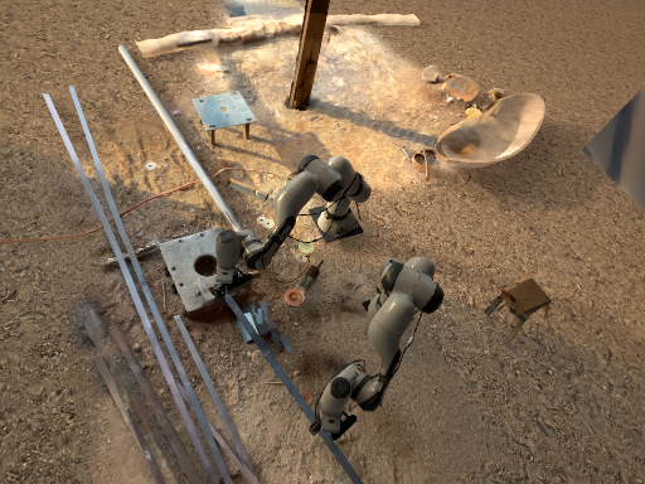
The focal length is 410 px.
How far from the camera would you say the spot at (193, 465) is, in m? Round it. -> Around 1.5 m.
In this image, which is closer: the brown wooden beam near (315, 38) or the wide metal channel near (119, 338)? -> The wide metal channel.
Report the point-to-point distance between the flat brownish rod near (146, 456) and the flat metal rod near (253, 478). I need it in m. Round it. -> Around 0.4 m.
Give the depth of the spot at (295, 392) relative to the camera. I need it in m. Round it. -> Around 1.7 m.
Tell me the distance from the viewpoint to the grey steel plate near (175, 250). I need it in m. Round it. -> Around 1.9 m.
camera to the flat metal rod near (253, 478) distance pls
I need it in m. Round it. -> Around 1.5 m.
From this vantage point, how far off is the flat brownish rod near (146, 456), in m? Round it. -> Around 1.5 m.
